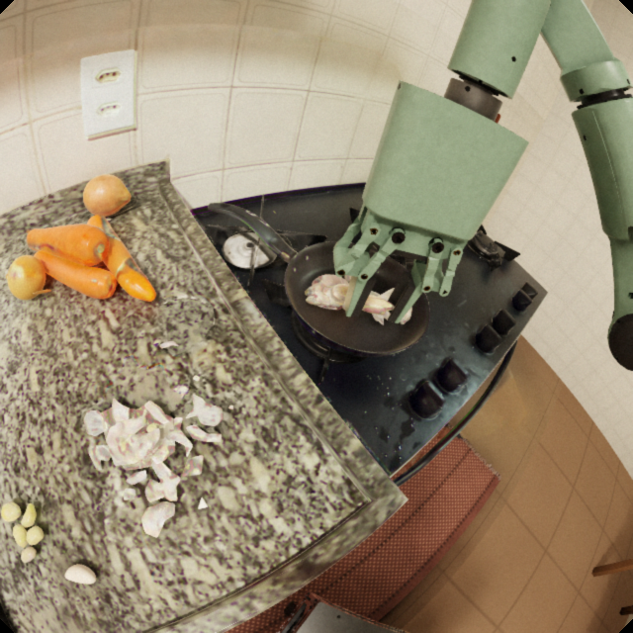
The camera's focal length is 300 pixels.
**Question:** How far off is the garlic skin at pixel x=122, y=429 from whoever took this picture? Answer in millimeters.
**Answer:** approx. 180 mm

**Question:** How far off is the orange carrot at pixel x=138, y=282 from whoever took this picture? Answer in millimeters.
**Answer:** approx. 257 mm

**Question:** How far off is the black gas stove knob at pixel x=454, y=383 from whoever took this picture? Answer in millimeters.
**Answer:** approx. 364 mm

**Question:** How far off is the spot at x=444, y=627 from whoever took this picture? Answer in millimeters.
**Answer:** approx. 610 mm

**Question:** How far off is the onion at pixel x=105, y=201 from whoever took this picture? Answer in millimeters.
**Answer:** approx. 313 mm

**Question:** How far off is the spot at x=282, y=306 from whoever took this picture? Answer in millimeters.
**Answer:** approx. 402 mm

